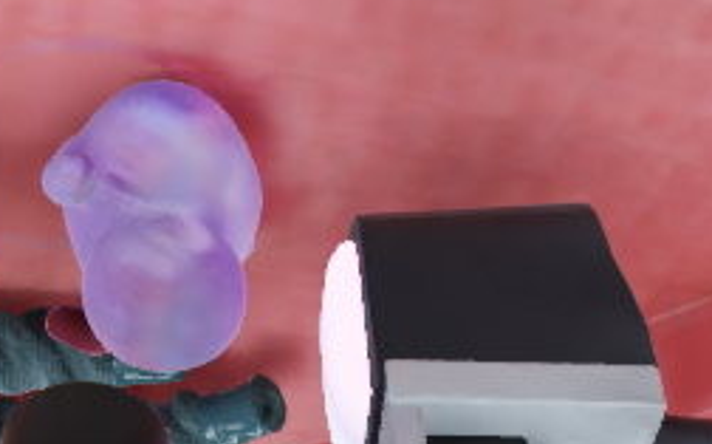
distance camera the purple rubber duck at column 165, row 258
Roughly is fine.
Around 13 cm.

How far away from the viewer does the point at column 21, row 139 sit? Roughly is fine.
Around 16 cm.

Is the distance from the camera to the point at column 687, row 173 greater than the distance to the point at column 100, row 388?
Yes.

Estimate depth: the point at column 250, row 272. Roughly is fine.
Around 18 cm.

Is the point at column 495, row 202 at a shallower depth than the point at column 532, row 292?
No.

